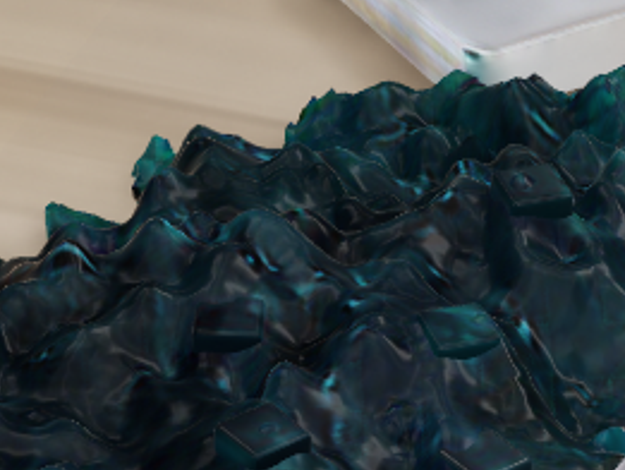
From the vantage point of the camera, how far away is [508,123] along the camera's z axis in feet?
4.280

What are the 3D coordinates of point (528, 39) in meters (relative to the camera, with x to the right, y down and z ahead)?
(0.071, -0.064, 1.352)

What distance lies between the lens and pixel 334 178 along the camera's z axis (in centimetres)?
127.3

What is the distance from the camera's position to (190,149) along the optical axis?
128.9 centimetres

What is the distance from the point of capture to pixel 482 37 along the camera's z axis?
1353 mm

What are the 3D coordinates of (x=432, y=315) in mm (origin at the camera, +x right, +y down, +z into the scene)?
(34, 23, 1175)

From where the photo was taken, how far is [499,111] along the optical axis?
1307 millimetres

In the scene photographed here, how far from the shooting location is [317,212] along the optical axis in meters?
1.267

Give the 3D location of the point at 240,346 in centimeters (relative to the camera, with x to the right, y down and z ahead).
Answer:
(-2.1, 3.2, 118.1)

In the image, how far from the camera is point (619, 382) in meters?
1.203

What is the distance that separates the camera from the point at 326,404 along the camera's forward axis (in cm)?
115.4

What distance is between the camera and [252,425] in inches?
44.29
